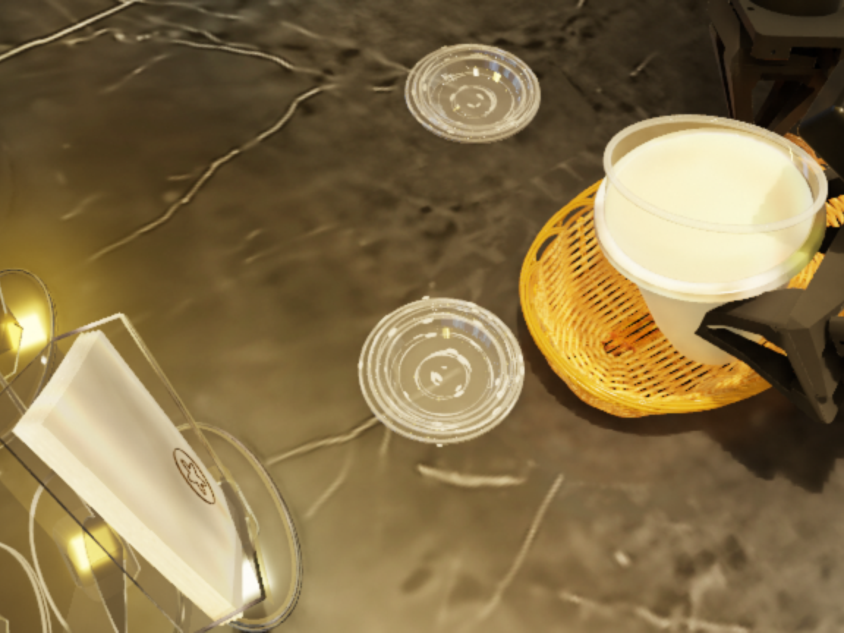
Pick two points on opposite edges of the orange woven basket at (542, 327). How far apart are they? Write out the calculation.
Real span: about 13.2 cm
Opposite edges: (541, 230), (689, 411)
Span in the image = sqrt((689 - 541)^2 + (411 - 230)^2) = 234 px
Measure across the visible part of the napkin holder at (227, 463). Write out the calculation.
Real span: about 16.8 cm
Opposite edges: (39, 353), (288, 616)
Span in the image = sqrt((288 - 39)^2 + (616 - 353)^2) = 362 px
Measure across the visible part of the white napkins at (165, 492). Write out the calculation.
Real span: about 11.0 cm
Opposite edges: (51, 378), (234, 561)
Span in the image = sqrt((234 - 51)^2 + (561 - 378)^2) = 259 px
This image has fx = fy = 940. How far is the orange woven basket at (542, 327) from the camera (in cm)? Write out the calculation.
Distance = focal length * real span / span in the image = 940 * 13.2 / 234 = 53.0 cm
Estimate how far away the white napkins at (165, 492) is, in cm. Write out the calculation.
Distance = focal length * real span / span in the image = 940 * 11.0 / 259 = 39.9 cm
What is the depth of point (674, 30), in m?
0.700
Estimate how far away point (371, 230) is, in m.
0.585
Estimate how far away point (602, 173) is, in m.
0.621
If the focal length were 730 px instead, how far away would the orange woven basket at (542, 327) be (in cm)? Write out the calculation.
Distance = focal length * real span / span in the image = 730 * 13.2 / 234 = 41.2 cm
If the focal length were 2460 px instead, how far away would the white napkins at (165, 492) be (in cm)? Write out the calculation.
Distance = focal length * real span / span in the image = 2460 * 11.0 / 259 = 104.5 cm
